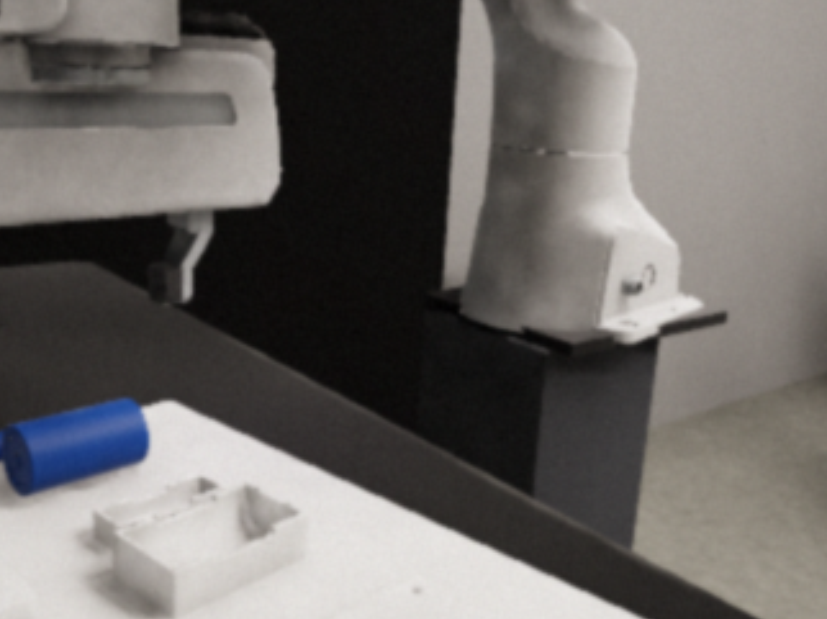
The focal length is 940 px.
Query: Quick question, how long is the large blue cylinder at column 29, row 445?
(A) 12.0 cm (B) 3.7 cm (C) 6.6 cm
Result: C
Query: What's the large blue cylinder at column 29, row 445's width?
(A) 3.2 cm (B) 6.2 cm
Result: A
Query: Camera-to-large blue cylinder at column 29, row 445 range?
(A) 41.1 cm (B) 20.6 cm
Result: A
